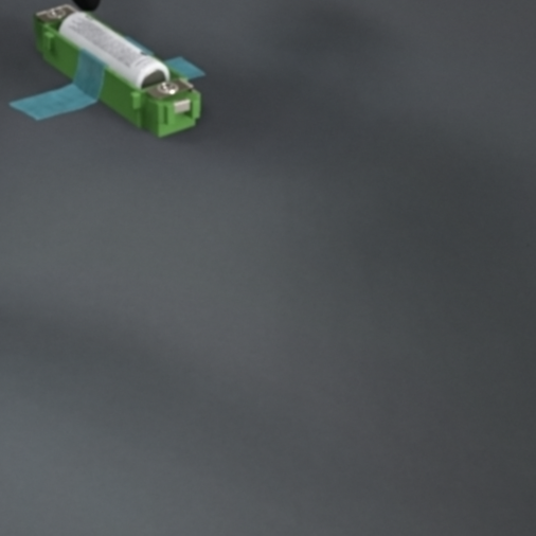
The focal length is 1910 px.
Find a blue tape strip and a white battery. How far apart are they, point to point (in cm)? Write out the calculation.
Blue tape strip: pixel (84, 77), depth ≈ 66.7 cm
White battery: pixel (123, 55), depth ≈ 65.6 cm
Difference across the image ≈ 1.6 cm
Depth difference = 66.7 - 65.6 = 1.1 cm
Straight-line distance = √(difference across the image² + depth difference²) = √(1.6² + 1.1²) = 1.9 cm
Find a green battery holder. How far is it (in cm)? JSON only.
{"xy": [166, 107], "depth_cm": 63.3}
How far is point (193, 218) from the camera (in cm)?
59.4
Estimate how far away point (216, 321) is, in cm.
54.4
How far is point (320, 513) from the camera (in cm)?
47.0
